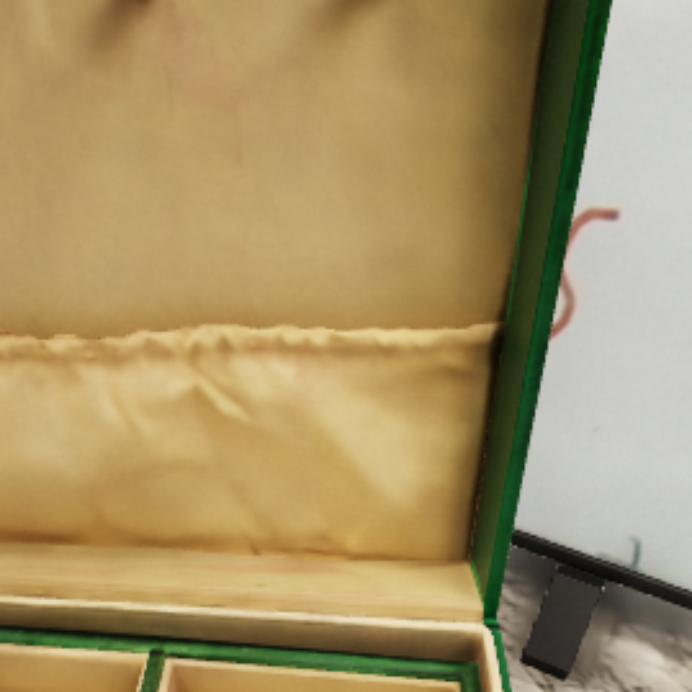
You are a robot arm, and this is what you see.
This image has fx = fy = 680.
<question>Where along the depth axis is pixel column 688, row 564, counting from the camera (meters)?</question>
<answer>0.20 meters</answer>
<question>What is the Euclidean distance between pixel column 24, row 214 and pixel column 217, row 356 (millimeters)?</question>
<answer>49 millimeters</answer>
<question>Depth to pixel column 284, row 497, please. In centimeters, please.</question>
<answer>15 centimeters</answer>
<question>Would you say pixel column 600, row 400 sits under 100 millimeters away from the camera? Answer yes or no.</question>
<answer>no</answer>
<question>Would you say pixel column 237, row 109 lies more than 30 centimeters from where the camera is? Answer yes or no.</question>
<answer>no</answer>
